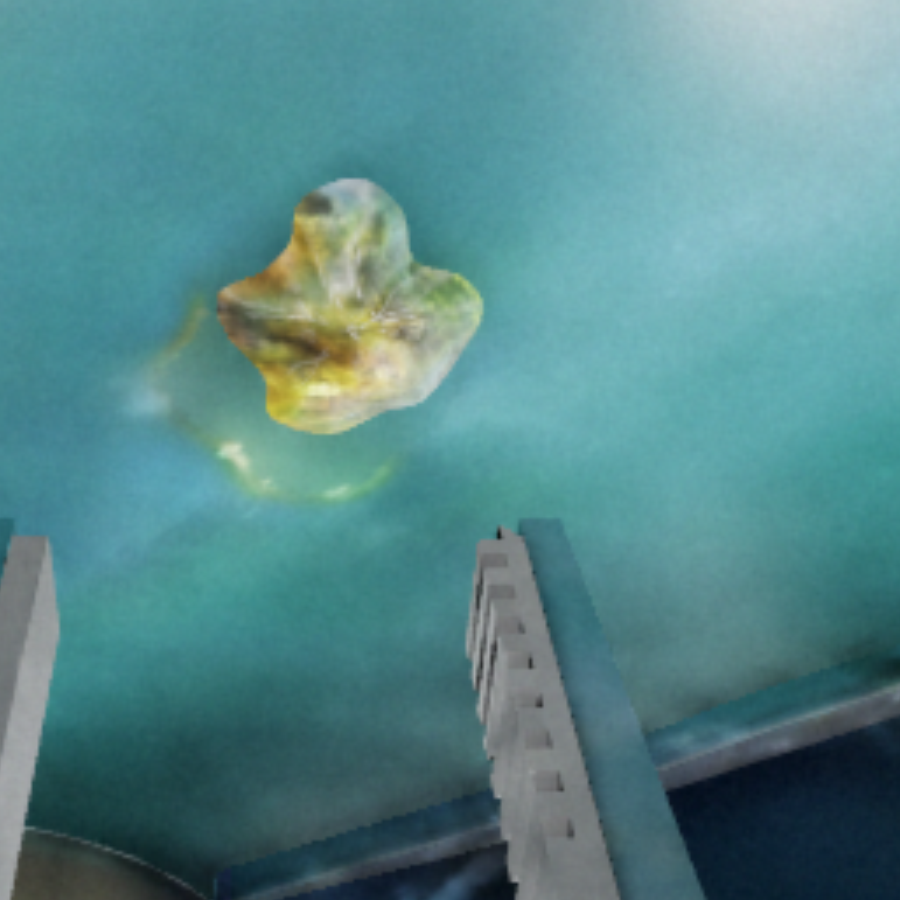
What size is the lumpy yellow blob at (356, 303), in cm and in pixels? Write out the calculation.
Physical size ≈ 1.9 cm
Edges: (266, 387), (410, 255)
Apparent size = √((410 − 266)² + (387 − 255)²) = 195 px
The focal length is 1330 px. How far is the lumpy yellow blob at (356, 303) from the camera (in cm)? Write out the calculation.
Depth = focal length × physical size / apparent size = 1330 × 1.9 / 195 = 13.0 cm
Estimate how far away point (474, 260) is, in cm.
12.0
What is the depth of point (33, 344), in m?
0.12
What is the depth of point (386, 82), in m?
0.11
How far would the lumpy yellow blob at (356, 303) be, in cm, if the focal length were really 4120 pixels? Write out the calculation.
Depth = focal length × physical size / apparent size = 4120 × 1.9 / 195 = 40.1 cm
